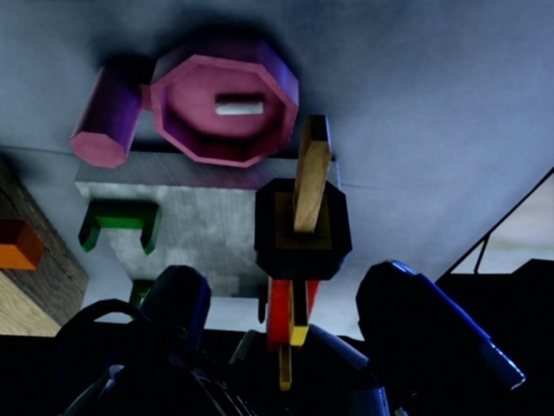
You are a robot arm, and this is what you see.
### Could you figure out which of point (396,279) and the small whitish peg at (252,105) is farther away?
the small whitish peg at (252,105)

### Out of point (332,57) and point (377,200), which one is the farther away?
point (377,200)

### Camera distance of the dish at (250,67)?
about 0.14 m

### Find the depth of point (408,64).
about 0.16 m

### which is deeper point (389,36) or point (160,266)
point (160,266)

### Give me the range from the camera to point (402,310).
about 0.12 m

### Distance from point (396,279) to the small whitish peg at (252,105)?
about 0.09 m

